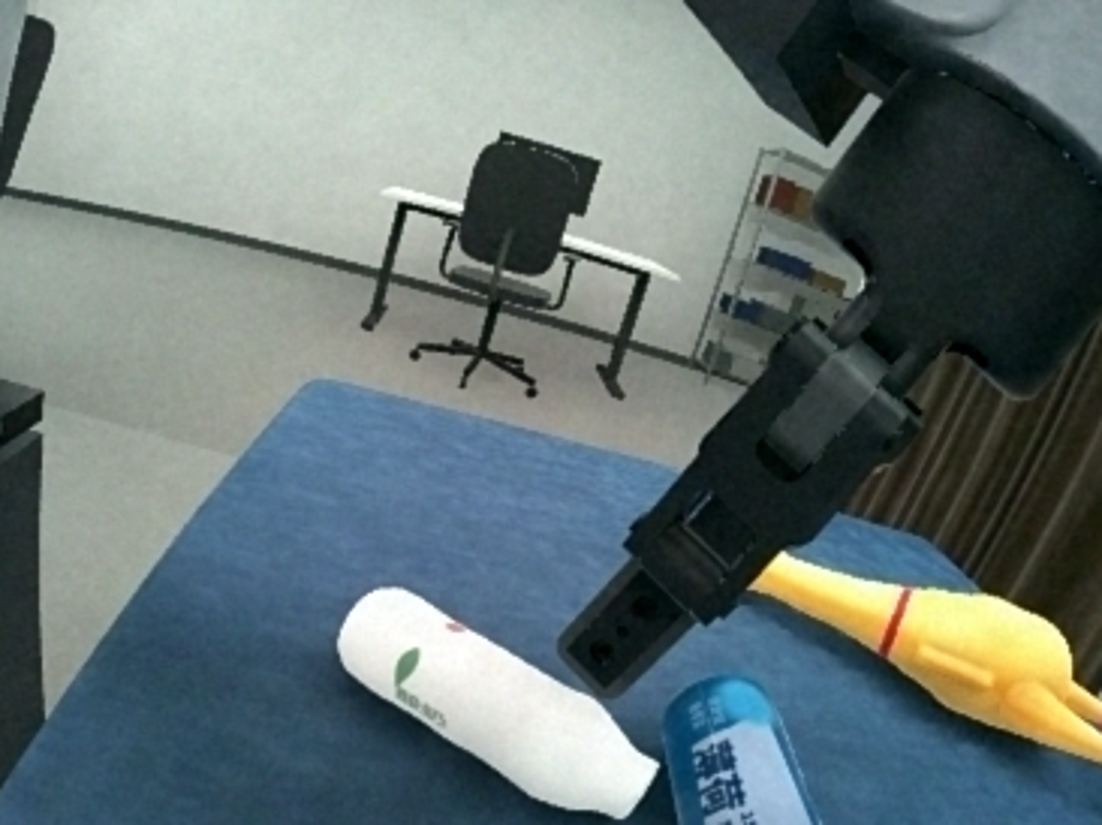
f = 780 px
Which sits closer to the camera, the yellow rubber chicken at <995, 675> or the blue spray bottle at <757, 787>, in this frame? Tell me briefly.
Answer:
the blue spray bottle
How wide should I open the fingers to get around the white bottle at <531, 733>? Tell me briefly.
Answer:
Looks like 0.035 m.
What's the depth to the white bottle at <531, 733>? Tell me briefly.
Answer:
Looks like 0.237 m.
